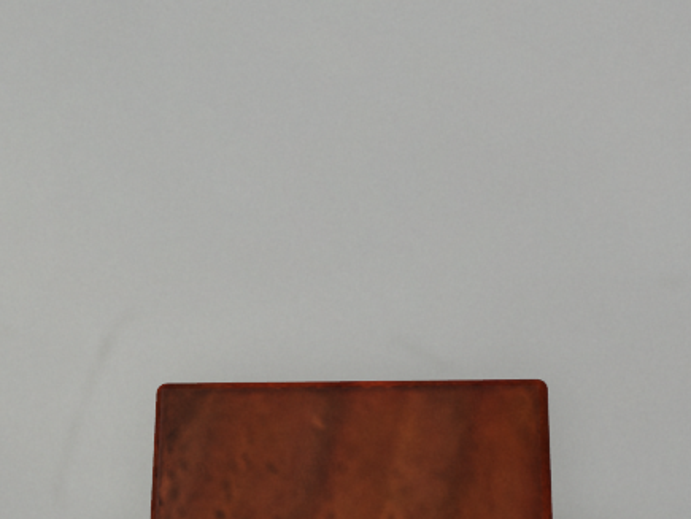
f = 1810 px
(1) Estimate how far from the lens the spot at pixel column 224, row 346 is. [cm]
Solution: 20.0 centimeters
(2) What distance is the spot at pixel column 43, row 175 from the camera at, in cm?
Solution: 21.1 centimeters
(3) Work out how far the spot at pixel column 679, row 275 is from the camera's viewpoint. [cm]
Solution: 20.0 centimeters
